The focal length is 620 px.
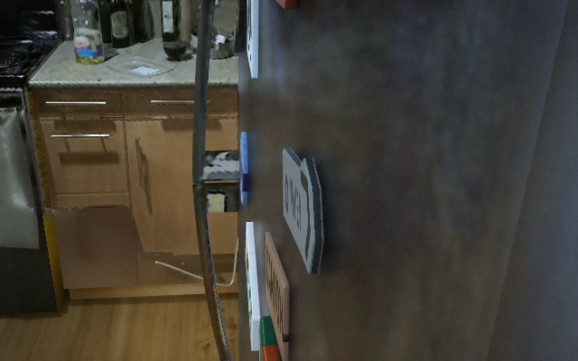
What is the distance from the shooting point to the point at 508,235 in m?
0.100

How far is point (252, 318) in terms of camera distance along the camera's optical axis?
474 mm

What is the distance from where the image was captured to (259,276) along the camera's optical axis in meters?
0.486

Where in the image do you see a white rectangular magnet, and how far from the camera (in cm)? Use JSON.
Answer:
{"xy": [252, 49], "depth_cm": 43.6}

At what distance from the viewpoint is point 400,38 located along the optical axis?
4.98 inches

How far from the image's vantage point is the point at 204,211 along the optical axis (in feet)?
2.742

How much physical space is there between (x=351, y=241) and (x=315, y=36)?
8.2cm

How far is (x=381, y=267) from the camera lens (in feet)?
0.475

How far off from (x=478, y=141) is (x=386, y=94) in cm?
4.1

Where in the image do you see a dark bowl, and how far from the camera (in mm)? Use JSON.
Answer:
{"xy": [171, 49], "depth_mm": 2244}

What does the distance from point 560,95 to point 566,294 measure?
33 millimetres

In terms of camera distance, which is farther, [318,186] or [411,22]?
[318,186]

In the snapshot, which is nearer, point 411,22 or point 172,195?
point 411,22

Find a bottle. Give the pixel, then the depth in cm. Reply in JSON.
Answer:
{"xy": [88, 53], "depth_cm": 216.3}

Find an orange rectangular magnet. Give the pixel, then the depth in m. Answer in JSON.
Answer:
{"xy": [277, 293], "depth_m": 0.323}

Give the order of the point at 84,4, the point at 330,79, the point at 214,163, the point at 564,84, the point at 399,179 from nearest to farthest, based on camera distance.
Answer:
the point at 564,84, the point at 399,179, the point at 330,79, the point at 214,163, the point at 84,4

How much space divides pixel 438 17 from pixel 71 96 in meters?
2.080

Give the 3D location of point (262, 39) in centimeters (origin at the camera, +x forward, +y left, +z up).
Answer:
(41.6, 1.8, 9.4)

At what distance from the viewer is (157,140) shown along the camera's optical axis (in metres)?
2.139

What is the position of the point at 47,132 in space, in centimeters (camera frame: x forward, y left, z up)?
(208.0, 80.6, 16.1)

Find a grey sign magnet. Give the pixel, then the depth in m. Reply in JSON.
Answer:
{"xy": [297, 180], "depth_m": 0.238}

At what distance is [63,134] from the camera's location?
2.058 m

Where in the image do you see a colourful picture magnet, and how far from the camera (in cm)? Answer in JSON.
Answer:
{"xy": [253, 318], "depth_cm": 47.1}
